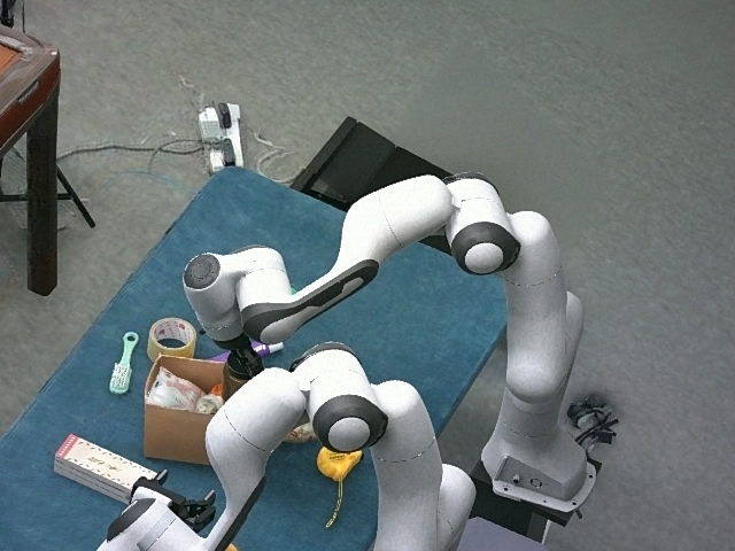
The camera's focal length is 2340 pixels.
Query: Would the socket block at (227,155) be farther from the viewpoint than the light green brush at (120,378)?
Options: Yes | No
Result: Yes
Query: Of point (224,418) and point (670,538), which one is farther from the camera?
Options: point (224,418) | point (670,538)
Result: point (670,538)
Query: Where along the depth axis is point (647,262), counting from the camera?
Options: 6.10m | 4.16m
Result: 6.10m
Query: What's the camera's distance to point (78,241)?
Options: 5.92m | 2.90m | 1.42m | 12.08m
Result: 5.92m
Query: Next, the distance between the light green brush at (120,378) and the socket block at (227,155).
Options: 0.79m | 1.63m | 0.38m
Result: 1.63m
